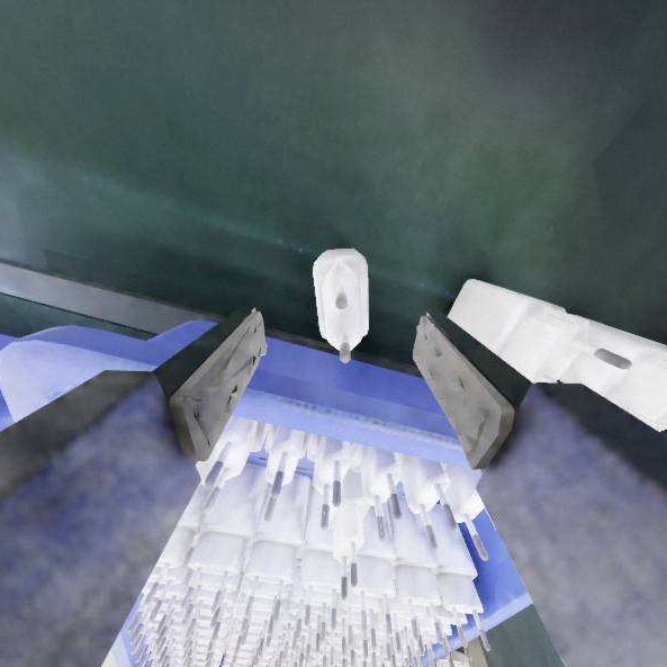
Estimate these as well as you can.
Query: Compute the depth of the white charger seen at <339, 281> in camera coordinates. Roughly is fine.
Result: About 0.08 meters.
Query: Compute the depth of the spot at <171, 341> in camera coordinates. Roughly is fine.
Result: About 0.13 meters.
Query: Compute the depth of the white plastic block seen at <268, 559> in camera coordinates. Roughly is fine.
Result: About 0.16 meters.
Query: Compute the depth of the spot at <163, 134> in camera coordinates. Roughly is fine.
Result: About 0.13 meters.
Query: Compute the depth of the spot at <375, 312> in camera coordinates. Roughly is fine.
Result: About 0.16 meters.
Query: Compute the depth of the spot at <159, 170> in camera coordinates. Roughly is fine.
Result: About 0.14 meters.
